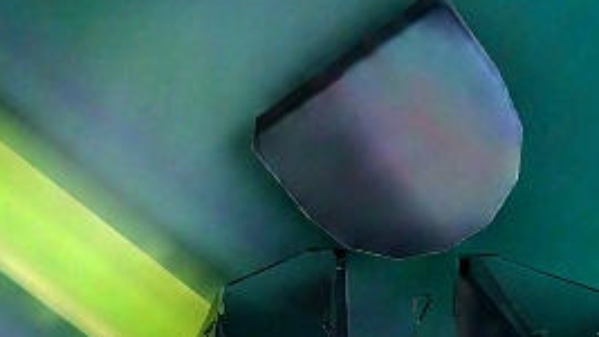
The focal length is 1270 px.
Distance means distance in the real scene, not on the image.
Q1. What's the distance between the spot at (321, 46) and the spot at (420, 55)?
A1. 0.010 m.

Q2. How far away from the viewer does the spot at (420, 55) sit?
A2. 0.096 m.

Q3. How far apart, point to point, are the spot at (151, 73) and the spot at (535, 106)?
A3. 0.031 m.

